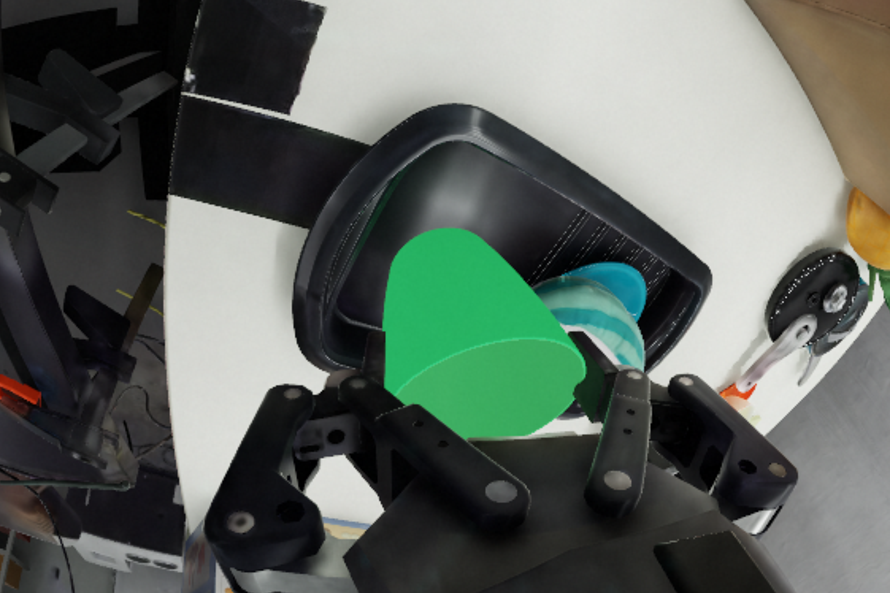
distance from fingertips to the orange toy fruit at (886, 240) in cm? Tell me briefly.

About 37.2 cm straight-line.

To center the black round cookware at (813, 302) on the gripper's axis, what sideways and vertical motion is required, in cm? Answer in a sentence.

Move the gripper 34.5 cm to the right and 1.8 cm down.

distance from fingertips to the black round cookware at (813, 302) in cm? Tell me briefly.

About 35.5 cm straight-line.

